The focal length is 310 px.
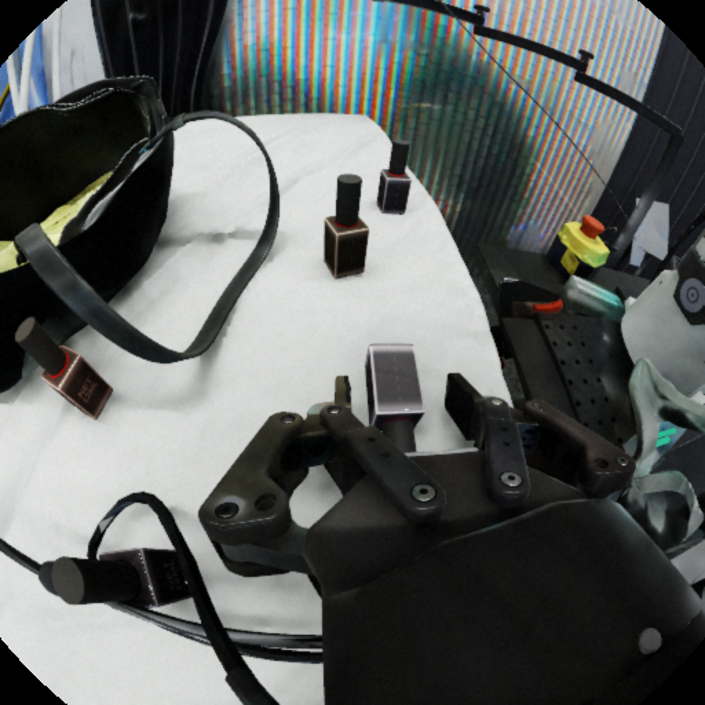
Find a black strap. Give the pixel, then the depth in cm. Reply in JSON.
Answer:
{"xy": [117, 134], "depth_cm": 20.9}

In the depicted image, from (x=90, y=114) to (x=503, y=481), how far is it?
0.398 metres

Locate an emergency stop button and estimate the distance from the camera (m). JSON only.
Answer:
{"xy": [579, 260], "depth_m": 0.376}

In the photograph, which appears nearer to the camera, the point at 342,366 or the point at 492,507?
the point at 492,507

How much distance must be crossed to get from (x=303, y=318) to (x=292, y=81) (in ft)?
3.456

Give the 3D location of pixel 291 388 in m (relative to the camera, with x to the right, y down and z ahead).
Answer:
(-0.037, 0.022, 0.186)

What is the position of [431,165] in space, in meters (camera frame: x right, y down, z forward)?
(0.301, -0.708, 1.015)

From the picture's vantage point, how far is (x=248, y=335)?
8.10 inches

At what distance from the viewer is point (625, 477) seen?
2.76 inches

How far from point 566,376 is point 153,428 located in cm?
38.6

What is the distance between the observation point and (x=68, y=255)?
0.133 m

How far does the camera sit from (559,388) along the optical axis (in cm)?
29.0

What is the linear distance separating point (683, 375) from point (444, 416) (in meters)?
0.301

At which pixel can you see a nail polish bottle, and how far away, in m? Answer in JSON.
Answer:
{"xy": [400, 402], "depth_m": 0.156}

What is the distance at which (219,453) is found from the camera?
16.0cm

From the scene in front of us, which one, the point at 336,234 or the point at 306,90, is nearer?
the point at 336,234

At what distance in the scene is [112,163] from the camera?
24.8cm

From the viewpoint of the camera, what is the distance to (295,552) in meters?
0.066

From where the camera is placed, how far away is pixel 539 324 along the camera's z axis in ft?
1.107

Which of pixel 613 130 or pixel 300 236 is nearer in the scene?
pixel 300 236
